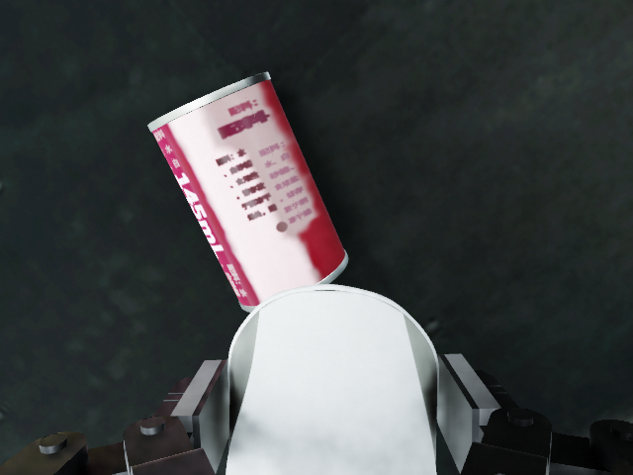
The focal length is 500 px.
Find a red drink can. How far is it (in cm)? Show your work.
Pixel: (245, 199)
Edge pixels: (197, 219), (309, 171)
Size in the image = √((309 − 197)² + (219 − 171)²) = 122 px
Actual size ≈ 5.0 cm
Distance from the camera = focal length × actual size ÷ size in the image = 500 × 5.0 ÷ 122 = 20.5 cm
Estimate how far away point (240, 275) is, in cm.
20.6
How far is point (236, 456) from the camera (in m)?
0.130
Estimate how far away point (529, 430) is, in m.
0.101
